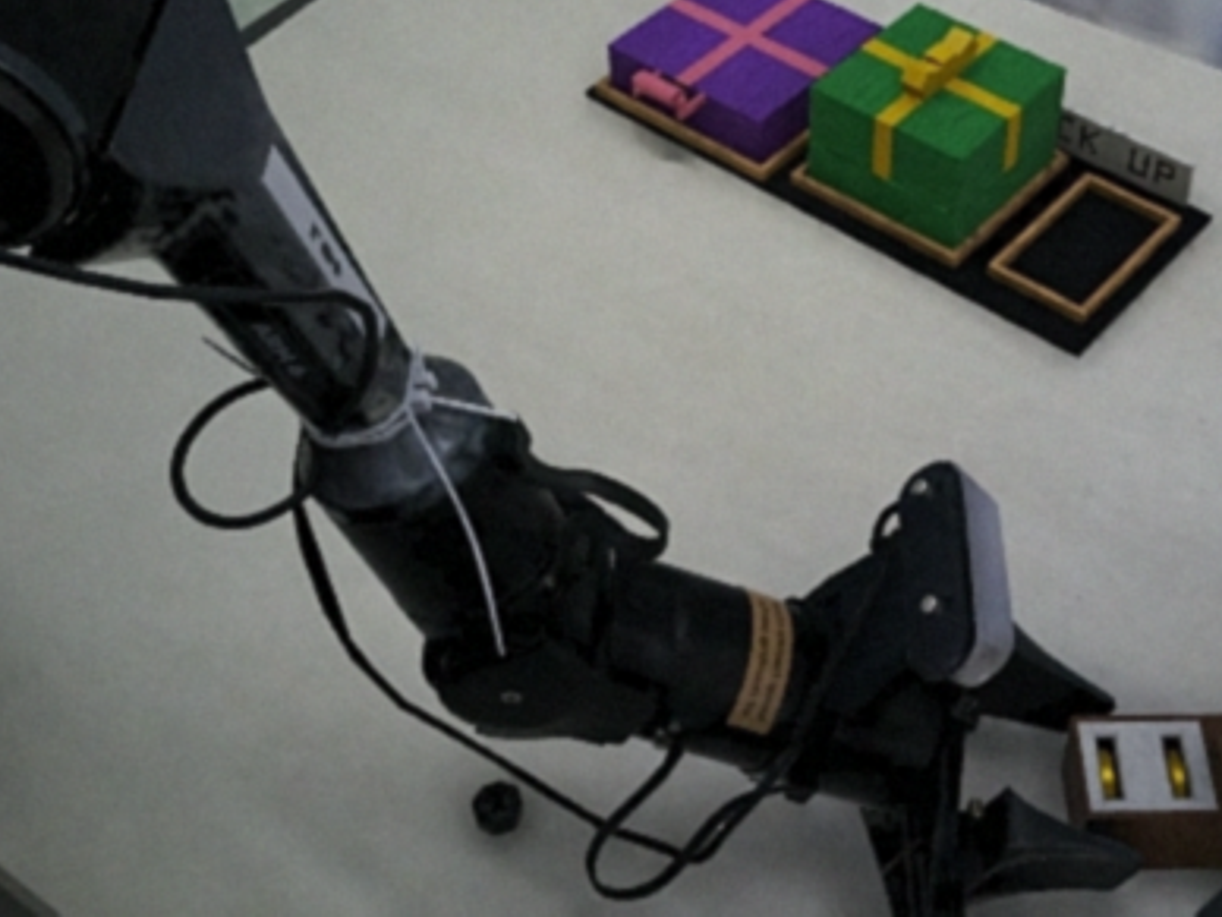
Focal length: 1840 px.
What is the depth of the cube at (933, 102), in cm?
90.2
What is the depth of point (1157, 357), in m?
0.85
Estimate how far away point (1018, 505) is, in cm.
78.6
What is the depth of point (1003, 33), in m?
1.03
